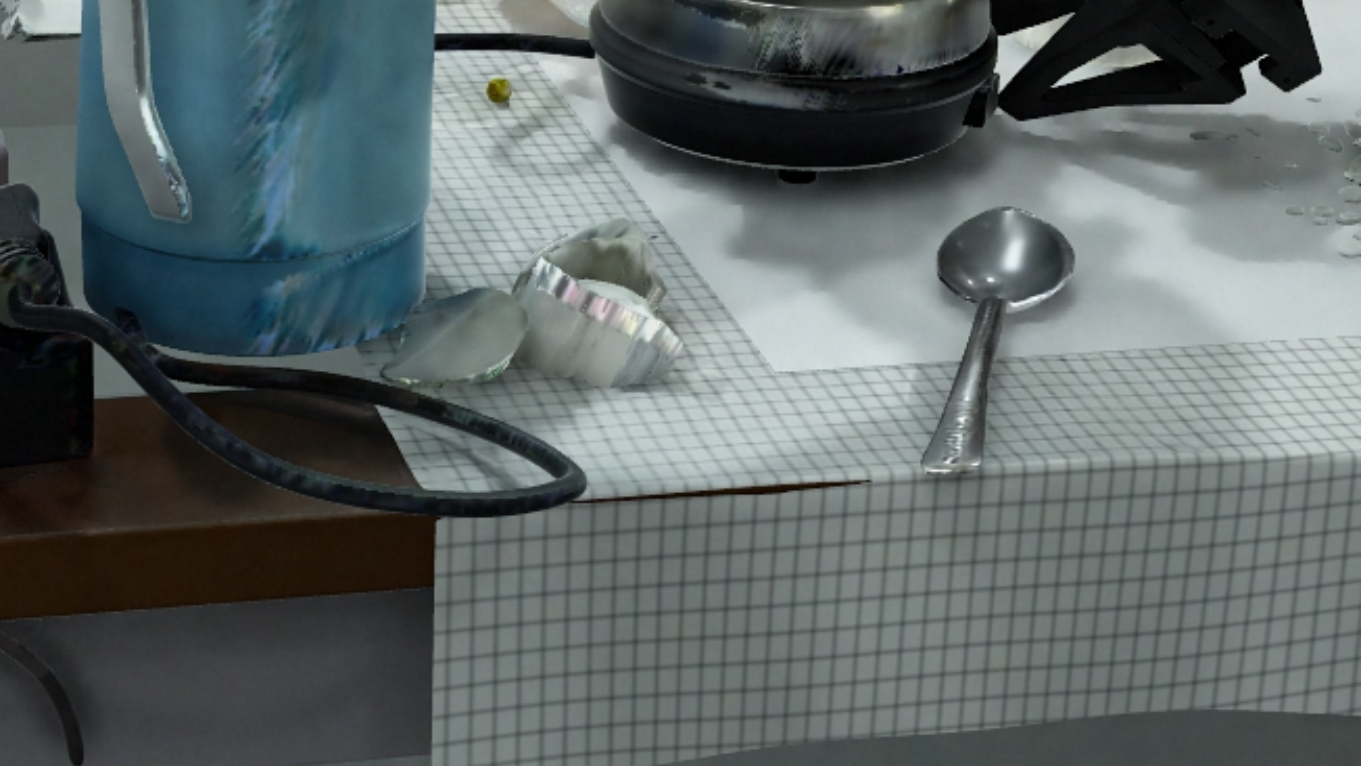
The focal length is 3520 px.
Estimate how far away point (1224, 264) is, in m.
1.11
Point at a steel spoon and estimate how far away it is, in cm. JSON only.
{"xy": [1019, 259], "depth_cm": 109.1}
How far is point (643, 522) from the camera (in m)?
0.94
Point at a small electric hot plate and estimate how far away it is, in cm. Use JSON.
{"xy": [869, 72], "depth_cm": 113.5}
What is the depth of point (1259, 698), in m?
1.00
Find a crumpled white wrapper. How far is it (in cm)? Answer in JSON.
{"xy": [612, 284], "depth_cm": 101.2}
